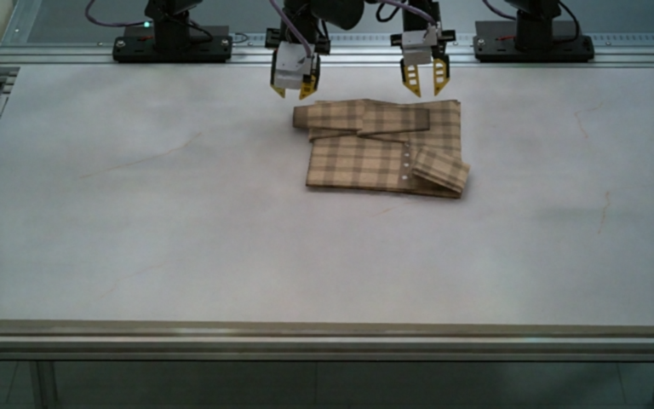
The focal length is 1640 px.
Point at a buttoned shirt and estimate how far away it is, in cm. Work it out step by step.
Position in the image: (381, 146)
Edge pixels: (312, 148), (461, 149)
Size in pixels = √((461 − 312)² + (149 − 148)²) = 149 px
Real size ≈ 22.4 cm
Depth = focal length × real size ÷ size in pixels = 1640 × 22.4 ÷ 149 = 246.6 cm
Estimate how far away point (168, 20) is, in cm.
271.6
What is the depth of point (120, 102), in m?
2.627
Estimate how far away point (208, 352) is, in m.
2.124
